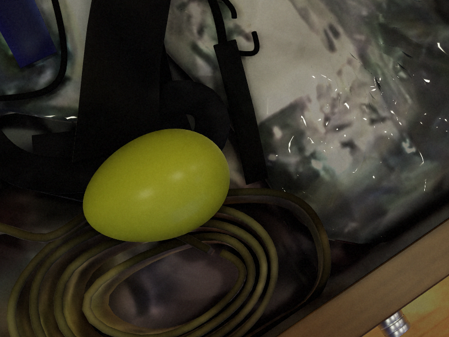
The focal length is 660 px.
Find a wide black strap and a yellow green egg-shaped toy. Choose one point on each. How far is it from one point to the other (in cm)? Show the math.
Wide black strap: at (134, 106), depth ~ 26.3 cm
Yellow green egg-shaped toy: at (118, 198), depth ~ 22.3 cm
Offset across the image ~ 3.8 cm
Depth offset = 26.3 - 22.3 = 4.0 cm
Distance = sqrt(offset across the image**2 + depth offset**2) = sqrt(3.8**2 + 4.0**2) = 5.5 cm
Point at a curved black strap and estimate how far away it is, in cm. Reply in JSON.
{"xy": [35, 178], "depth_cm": 26.2}
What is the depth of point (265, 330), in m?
0.248
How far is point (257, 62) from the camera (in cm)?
28.6
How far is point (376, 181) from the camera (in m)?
0.289
